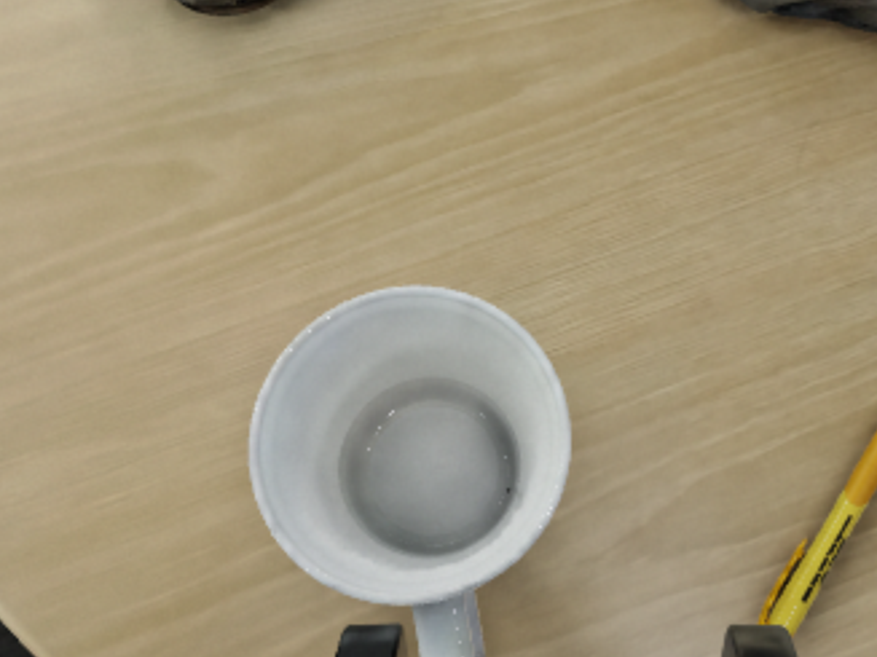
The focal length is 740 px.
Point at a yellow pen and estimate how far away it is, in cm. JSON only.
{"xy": [813, 564], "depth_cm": 28.9}
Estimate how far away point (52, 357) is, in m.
0.308
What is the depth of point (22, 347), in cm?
30.9
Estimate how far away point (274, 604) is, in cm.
28.3
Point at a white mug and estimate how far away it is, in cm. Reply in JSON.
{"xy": [395, 433], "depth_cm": 30.0}
